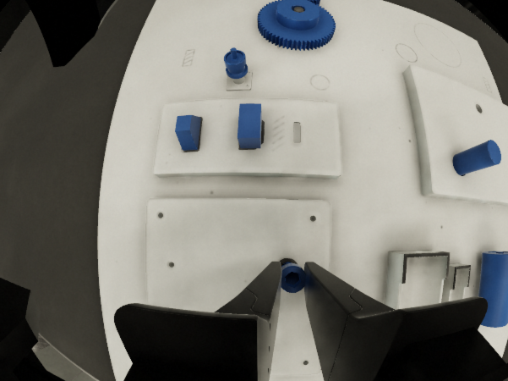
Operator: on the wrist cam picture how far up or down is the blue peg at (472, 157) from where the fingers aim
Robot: Estimate: 6.3 cm up.
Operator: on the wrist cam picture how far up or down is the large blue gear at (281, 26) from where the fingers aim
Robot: Estimate: 15.6 cm up.
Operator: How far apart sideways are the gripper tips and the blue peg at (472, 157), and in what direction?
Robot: Best guess: 12.2 cm to the right.
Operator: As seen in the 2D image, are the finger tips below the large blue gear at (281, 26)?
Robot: Yes.
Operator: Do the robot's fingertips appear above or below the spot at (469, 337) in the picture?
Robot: The robot's fingertips appear above the spot at (469, 337) in the picture.
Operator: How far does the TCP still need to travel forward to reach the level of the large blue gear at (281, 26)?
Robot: I'd say 7.8 cm.
